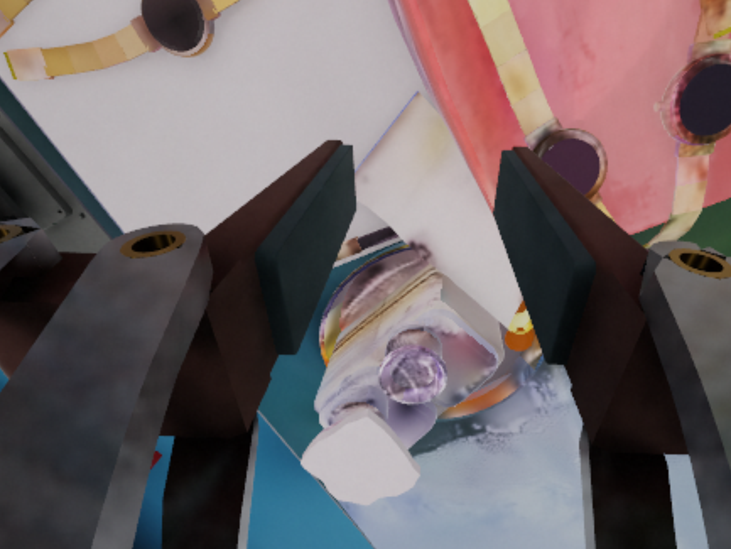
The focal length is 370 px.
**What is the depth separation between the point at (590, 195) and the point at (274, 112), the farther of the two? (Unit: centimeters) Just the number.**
8.2

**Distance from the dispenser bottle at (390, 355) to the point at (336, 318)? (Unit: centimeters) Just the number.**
11.3

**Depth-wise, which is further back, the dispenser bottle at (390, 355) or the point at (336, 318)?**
point at (336, 318)

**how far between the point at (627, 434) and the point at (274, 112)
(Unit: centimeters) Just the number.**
25.7

